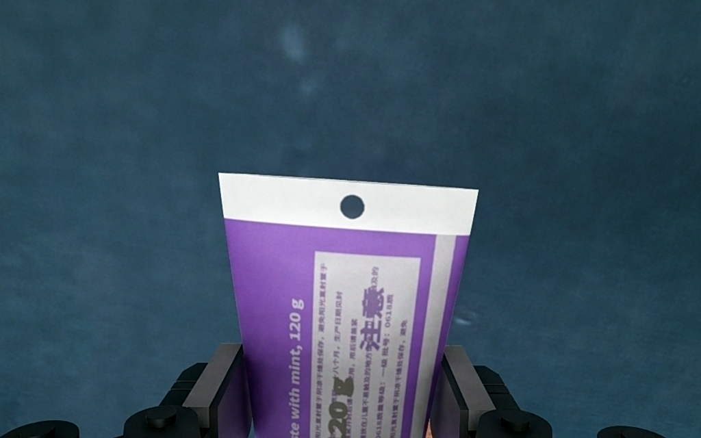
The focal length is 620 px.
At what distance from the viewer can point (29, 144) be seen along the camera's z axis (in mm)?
305

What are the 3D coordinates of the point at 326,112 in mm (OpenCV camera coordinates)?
(-12, -52, 300)

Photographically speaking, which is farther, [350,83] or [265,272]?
[350,83]

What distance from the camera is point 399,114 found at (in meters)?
0.30

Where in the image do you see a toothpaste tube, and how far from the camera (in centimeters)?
(340, 344), 12.9 centimeters

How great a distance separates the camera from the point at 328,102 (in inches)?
11.73

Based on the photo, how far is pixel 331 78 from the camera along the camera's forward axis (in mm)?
293

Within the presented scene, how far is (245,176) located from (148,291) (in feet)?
0.78

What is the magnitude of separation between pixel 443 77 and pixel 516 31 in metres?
0.04

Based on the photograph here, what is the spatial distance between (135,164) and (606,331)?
0.27m

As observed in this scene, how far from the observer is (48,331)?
34.9cm

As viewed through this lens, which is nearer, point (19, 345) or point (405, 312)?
point (405, 312)

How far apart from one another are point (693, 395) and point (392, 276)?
33.0 cm

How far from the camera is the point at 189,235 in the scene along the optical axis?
326 millimetres

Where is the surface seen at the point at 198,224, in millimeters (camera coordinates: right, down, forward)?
(-80, 3, 323)

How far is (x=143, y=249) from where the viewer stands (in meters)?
0.33

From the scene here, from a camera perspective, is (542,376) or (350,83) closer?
(350,83)

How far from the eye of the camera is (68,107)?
0.978 ft
